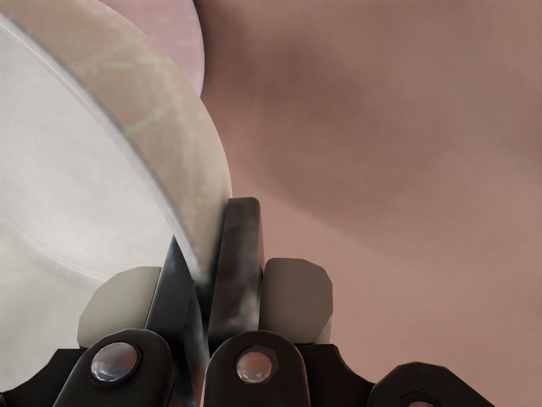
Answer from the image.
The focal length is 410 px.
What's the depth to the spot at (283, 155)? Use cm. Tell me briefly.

The spot at (283, 155) has a depth from the camera of 19.9 centimeters.

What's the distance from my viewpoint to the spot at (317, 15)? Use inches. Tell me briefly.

The spot at (317, 15) lies at roughly 6.4 inches from the camera.

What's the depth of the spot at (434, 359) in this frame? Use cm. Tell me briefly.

The estimated depth of the spot at (434, 359) from the camera is 24.0 centimeters.

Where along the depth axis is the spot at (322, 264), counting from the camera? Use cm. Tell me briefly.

The spot at (322, 264) appears at a camera distance of 22.7 centimeters.

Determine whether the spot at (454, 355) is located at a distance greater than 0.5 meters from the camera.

No

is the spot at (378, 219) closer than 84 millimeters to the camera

No

